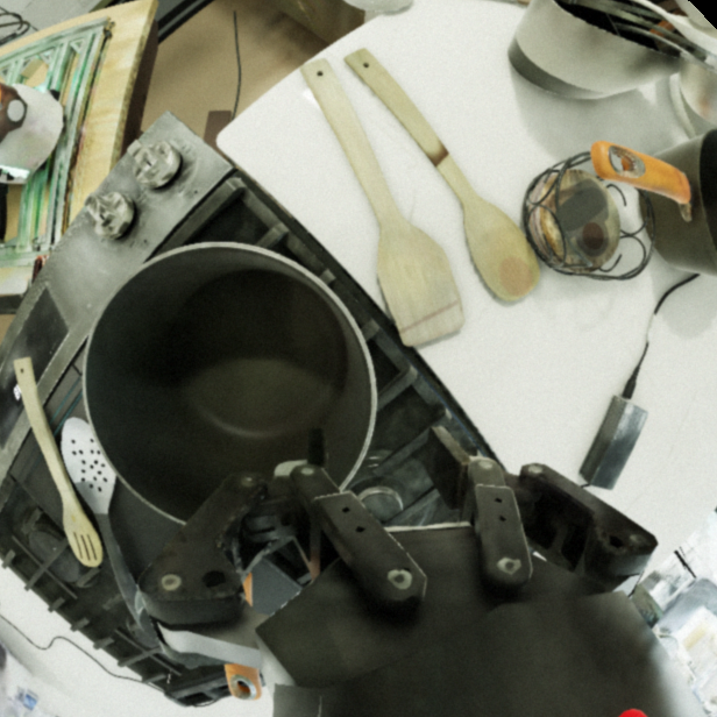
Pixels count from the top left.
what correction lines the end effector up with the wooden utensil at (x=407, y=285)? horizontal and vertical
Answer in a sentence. In the wrist camera view, aligning the jaws with the wooden utensil at (x=407, y=285) takes a move of 6.4 centimetres right and 6.9 centimetres up.
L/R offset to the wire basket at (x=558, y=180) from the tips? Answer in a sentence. The lateral move that lines the hand up with the wire basket at (x=558, y=180) is 17.2 centimetres right.
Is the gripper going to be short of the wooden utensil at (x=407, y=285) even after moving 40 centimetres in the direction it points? No
